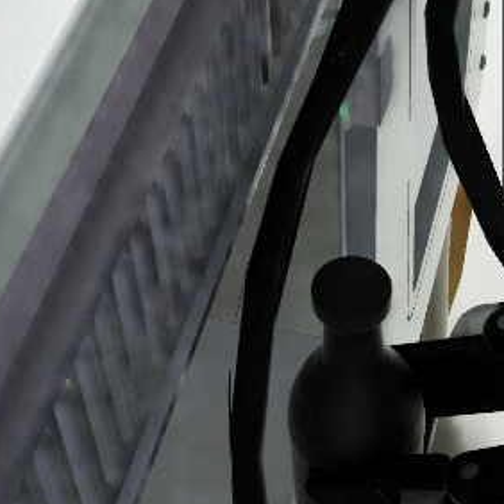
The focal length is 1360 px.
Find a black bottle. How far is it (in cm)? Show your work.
Position in the image: (345, 420)
Edges: (287, 424), (425, 424)
Apparent size = 425 - 287 = 138 px
True size ≈ 3.1 cm
Depth = focal length · true size / apparent size = 1360 · 3.1 / 138 = 30.6 cm
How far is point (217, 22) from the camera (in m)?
0.18
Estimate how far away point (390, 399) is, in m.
0.30
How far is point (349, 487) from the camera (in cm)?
30.0
